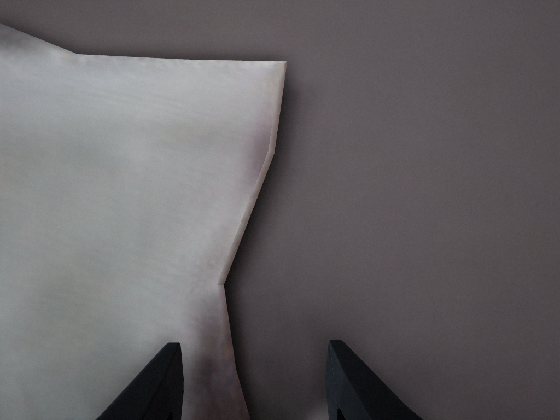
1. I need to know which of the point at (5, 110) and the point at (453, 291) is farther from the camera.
The point at (453, 291)
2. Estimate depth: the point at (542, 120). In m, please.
0.149 m
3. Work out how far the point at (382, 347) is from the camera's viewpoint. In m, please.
0.140 m
